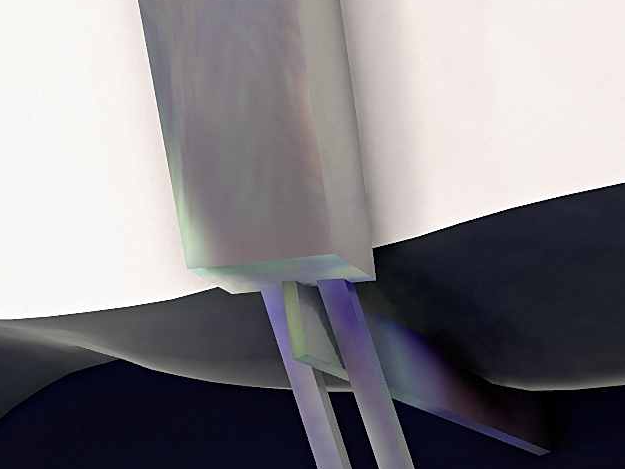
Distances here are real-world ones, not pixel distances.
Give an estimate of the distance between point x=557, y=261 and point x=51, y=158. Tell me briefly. Around 11.8 centimetres, point to point.
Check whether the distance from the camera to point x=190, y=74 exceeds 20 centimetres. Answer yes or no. yes
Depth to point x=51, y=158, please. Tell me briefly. Close to 36.1 centimetres.
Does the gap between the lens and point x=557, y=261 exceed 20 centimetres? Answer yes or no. yes
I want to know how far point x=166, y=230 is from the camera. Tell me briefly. Approximately 33.9 centimetres.
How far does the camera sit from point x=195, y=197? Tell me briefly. The depth is 31.6 centimetres.
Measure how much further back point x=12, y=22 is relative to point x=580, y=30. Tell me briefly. Looks like 7.6 centimetres.
